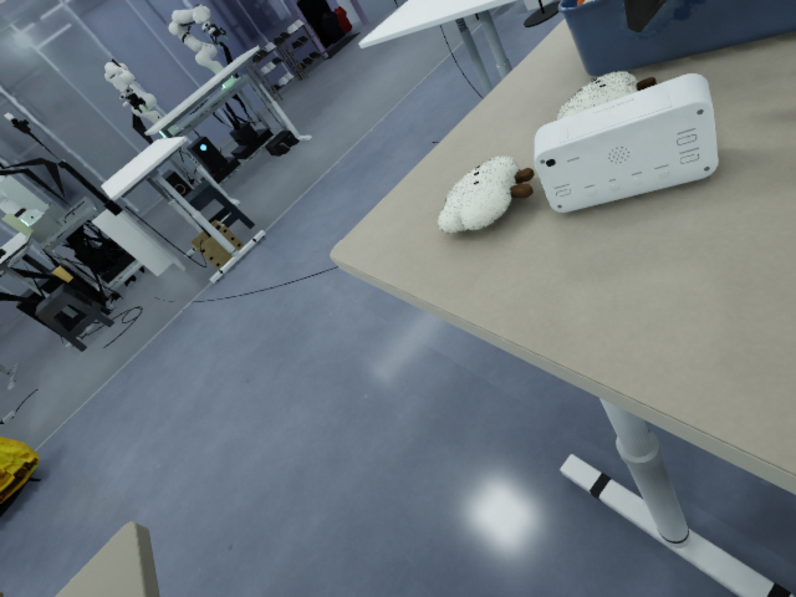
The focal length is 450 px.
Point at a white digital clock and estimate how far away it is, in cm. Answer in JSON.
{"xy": [567, 158], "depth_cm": 38.5}
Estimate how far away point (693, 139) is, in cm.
34.6
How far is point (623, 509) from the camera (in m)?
1.008
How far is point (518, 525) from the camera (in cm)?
114.0
